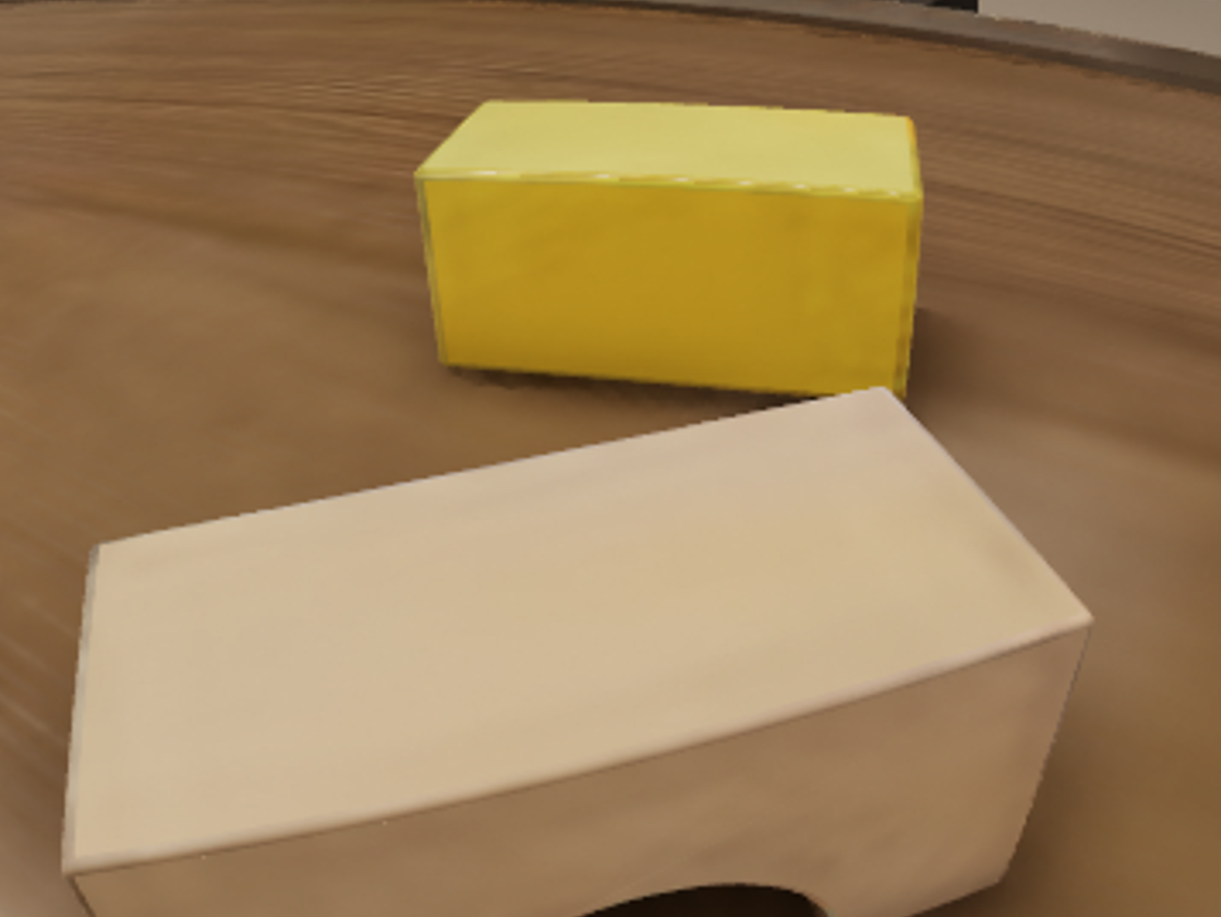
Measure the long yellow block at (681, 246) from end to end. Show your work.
Actual size ≈ 6.0 cm
Edges: (424, 232), (919, 259)
Size in the image = √((919 − 424)² + (259 − 232)²) = 496 px
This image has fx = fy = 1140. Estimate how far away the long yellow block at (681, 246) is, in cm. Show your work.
Distance from the camera = focal length × actual size / size in the image = 1140 × 6.0 / 496 = 13.8 cm
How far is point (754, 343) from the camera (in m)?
0.134
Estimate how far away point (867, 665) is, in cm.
6.1
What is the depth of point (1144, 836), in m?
0.077
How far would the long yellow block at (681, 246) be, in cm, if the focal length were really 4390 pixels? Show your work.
Distance from the camera = focal length × actual size / size in the image = 4390 × 6.0 / 496 = 53.1 cm
